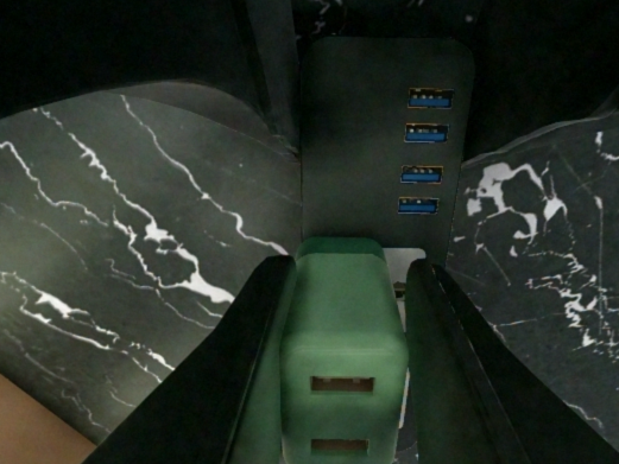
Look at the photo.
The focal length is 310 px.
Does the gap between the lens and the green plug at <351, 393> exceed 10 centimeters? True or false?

False.

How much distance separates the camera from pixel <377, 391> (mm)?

61 millimeters.

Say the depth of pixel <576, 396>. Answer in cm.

16.9 centimeters.

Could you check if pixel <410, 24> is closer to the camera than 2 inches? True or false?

False.

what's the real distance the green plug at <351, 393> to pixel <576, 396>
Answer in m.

0.188 meters.

